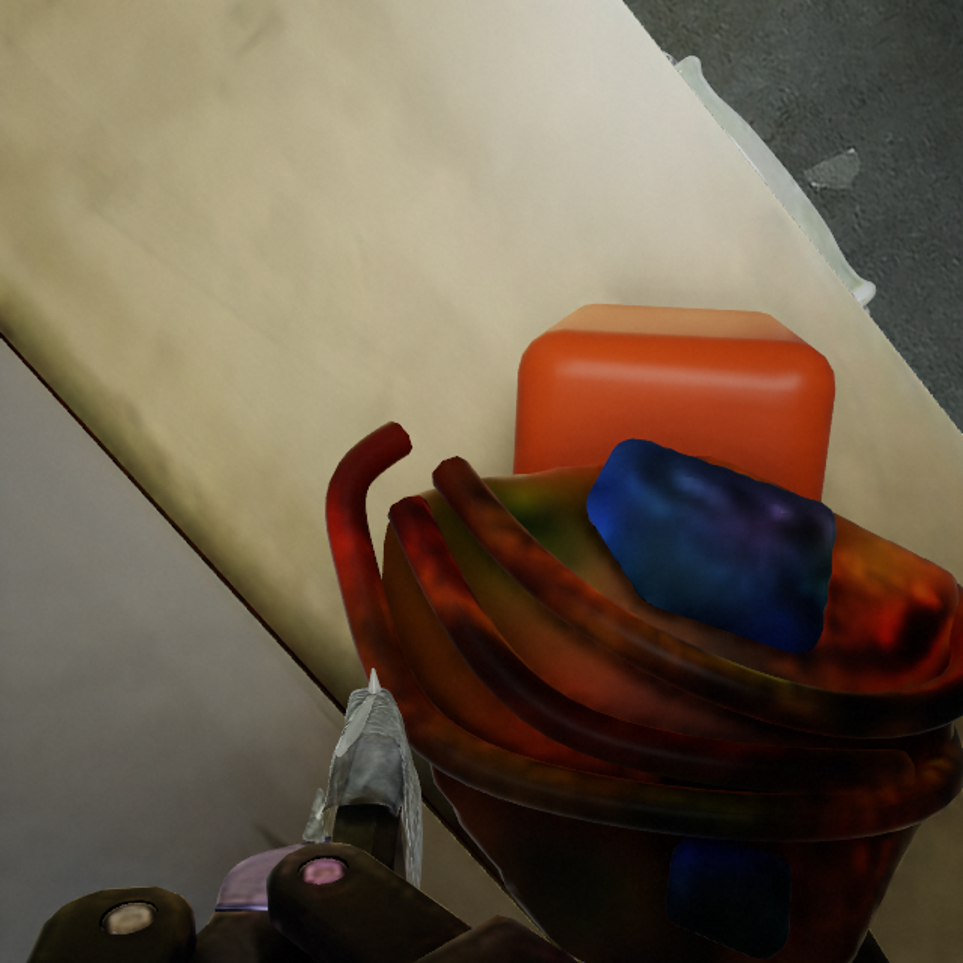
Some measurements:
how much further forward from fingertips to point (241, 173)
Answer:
144 millimetres.
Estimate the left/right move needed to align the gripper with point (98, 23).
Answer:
Left 132 millimetres.
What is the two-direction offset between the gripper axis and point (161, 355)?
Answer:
Left 121 millimetres and up 47 millimetres.
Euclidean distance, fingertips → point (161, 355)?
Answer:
198 millimetres.
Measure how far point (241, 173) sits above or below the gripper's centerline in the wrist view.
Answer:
Up 96 millimetres.
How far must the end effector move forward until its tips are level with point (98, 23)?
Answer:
151 millimetres.
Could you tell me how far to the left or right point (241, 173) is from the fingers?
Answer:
Left 94 millimetres.
